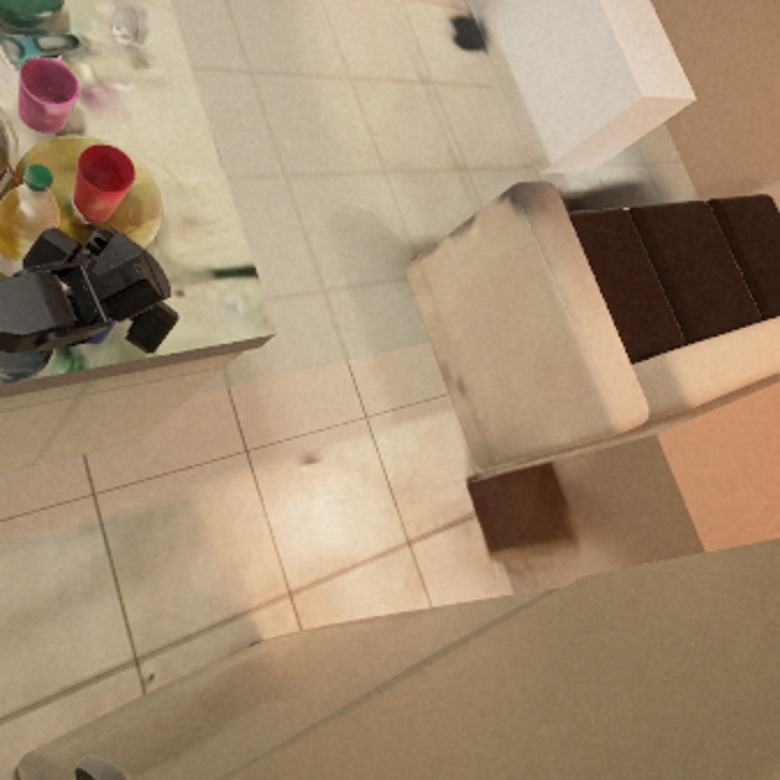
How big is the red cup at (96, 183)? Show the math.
Actual size ~ 12.8 cm
Endpoints: (76, 214), (119, 150)
Size in the image = sqrt((119 - 76)**2 + (214 - 150)**2) = 77 px
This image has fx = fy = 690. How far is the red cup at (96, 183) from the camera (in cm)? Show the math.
Distance = focal length * actual size / size in the image = 690 * 12.8 / 77 = 114.7 cm
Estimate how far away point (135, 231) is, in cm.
116.0
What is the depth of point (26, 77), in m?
1.103
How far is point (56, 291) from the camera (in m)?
0.681
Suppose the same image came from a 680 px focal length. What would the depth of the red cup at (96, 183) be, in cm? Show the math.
Distance = focal length * actual size / size in the image = 680 * 12.8 / 77 = 113.0 cm
